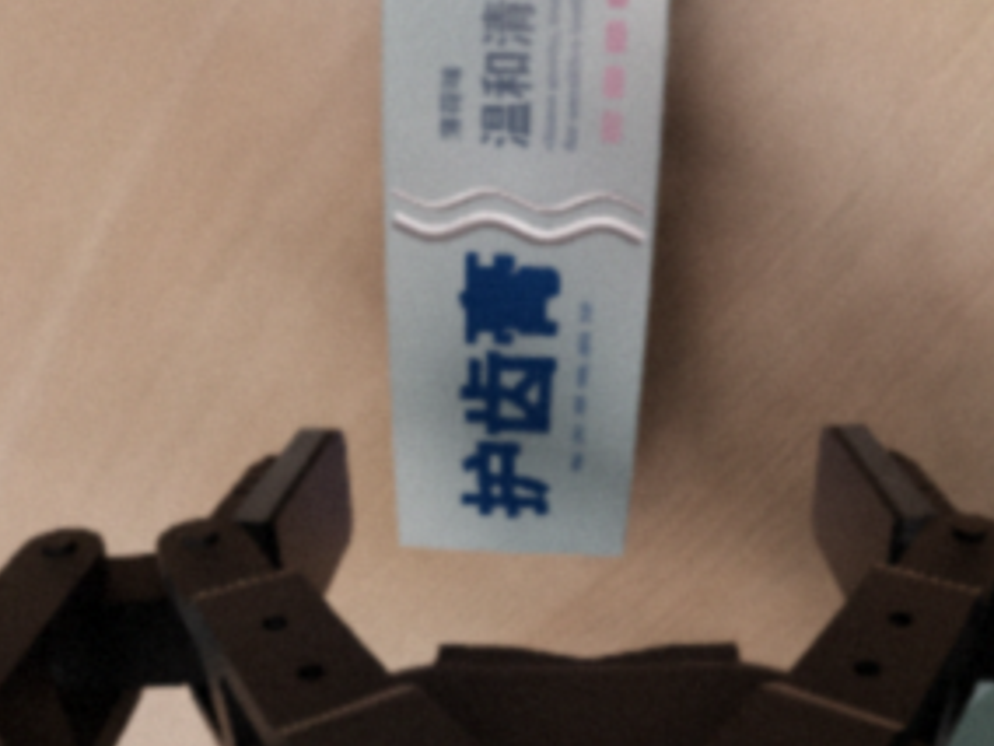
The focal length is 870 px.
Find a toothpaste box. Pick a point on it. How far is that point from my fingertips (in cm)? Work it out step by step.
Where the fingertips would meet: at (582, 470), depth ≈ 15.0 cm
Toothpaste box: at (519, 257), depth ≈ 18.2 cm
Forward = object depth - fingertip depth = 18.2 - 15.0 = 3.2 cm
Right of the fingertips ≈ -1.1 cm
Down from the fingertips ≈ -3.8 cm
Straight-line distance = √(forward² + right² + down²) = √(3.2² + (-1.1)² + (-3.8)²) = 5.1 cm
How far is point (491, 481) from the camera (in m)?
0.202
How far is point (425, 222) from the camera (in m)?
0.179
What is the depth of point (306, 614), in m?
0.078
